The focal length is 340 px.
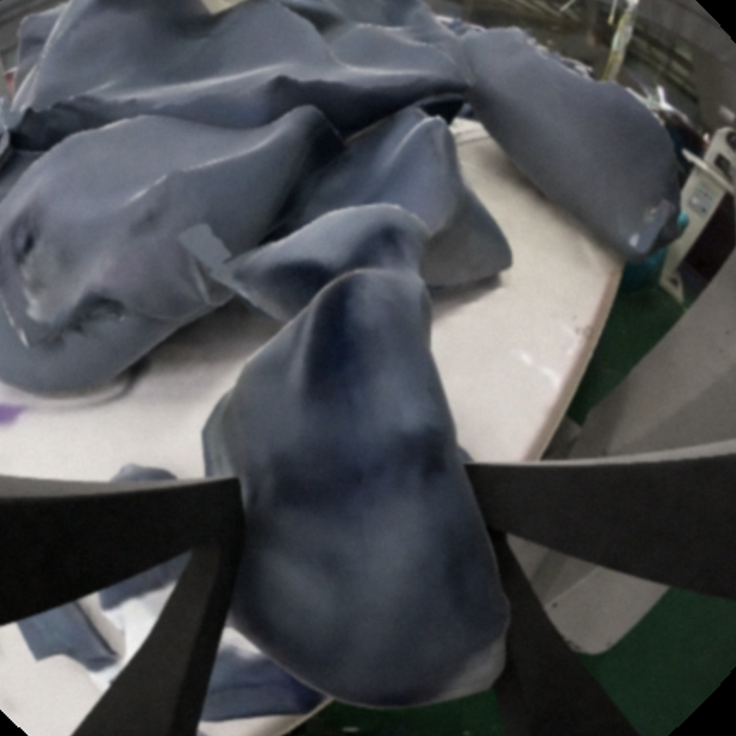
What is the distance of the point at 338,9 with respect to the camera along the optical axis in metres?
0.310

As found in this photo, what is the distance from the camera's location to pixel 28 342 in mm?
180

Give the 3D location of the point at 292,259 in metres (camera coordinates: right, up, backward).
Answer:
(-0.023, 0.033, -0.098)

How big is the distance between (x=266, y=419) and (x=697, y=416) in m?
0.390

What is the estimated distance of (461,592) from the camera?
35mm

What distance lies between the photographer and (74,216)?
157 millimetres

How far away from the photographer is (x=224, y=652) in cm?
13.4

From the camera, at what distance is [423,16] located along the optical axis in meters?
0.305

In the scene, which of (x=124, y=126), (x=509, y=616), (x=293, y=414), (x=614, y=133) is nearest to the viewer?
(x=509, y=616)

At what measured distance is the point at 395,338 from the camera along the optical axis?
0.057 meters

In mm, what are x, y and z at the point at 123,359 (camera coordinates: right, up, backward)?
(-199, 5, -229)

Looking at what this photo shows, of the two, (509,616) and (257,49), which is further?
(257,49)

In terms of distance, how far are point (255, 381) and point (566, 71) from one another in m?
0.595

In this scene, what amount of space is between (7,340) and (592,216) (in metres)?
0.729

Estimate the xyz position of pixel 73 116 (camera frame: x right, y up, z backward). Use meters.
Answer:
(-0.308, 0.265, -0.191)

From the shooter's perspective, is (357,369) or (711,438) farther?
(711,438)

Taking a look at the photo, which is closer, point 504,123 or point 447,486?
point 447,486

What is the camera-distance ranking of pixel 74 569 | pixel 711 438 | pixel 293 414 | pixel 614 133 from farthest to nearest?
pixel 614 133, pixel 711 438, pixel 293 414, pixel 74 569

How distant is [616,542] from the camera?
22 mm

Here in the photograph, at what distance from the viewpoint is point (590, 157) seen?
346 mm

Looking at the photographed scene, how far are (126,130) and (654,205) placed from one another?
643mm

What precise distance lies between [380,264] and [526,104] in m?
0.523

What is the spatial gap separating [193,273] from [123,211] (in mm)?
70
